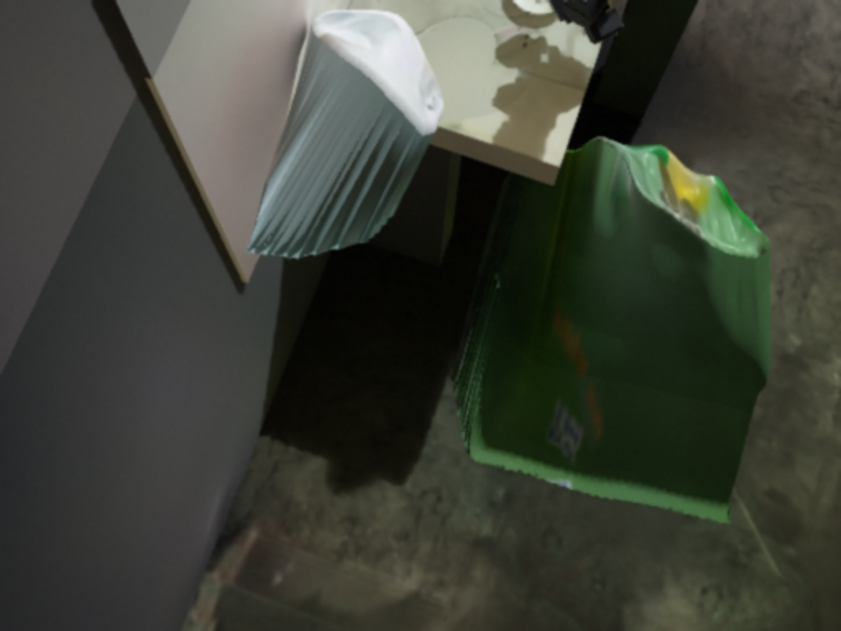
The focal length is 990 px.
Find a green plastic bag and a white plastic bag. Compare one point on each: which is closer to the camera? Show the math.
Green plastic bag: pixel (669, 359), depth: about 206.3 cm
White plastic bag: pixel (347, 71), depth: about 162.6 cm
Depths: 162.6 < 206.3
Answer: white plastic bag
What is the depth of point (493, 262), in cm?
221.5
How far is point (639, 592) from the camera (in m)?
2.29
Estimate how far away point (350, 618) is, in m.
2.26
